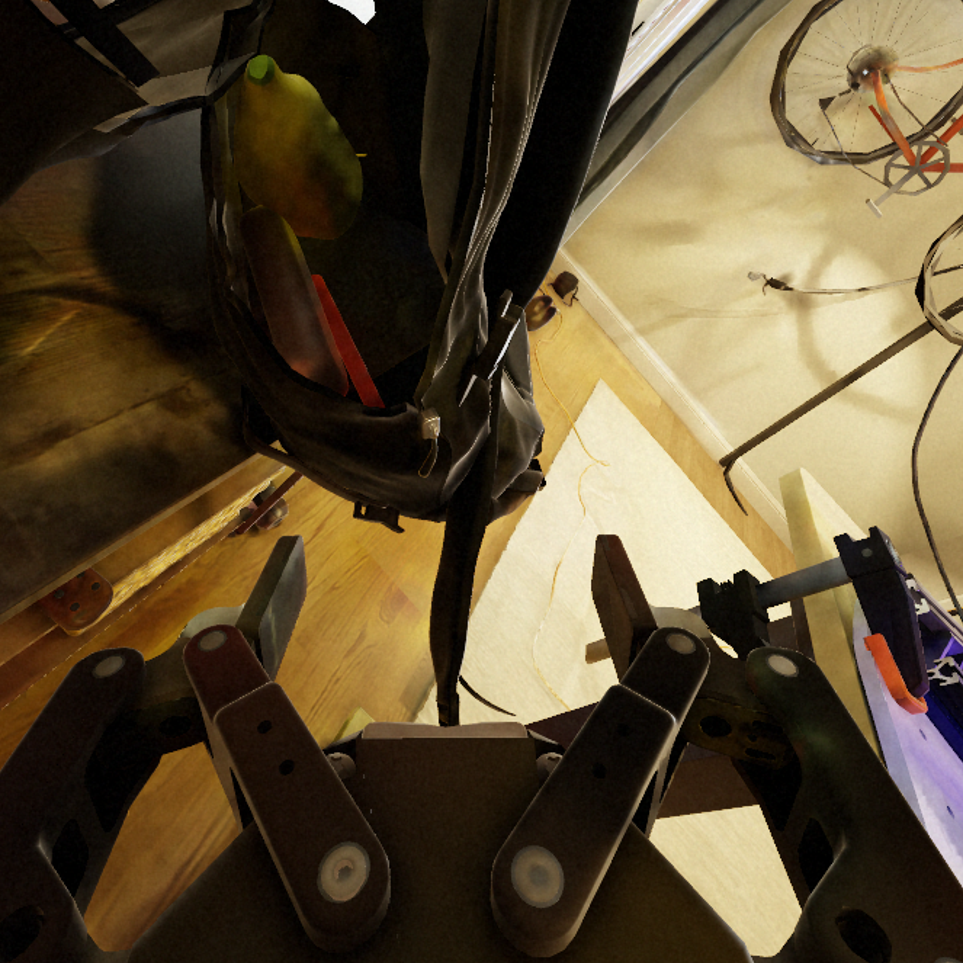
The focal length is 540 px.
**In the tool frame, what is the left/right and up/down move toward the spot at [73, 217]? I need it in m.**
Left: 0.209 metres; up: 0.090 metres.

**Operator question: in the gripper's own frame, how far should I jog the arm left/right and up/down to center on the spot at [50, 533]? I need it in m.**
Left: 0.157 metres; down: 0.022 metres.

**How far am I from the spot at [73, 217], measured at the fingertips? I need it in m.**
0.285 metres.

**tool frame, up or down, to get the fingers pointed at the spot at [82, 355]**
Up.

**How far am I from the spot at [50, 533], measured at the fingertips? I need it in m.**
0.162 metres.

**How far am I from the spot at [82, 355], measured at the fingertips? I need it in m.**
0.208 metres.

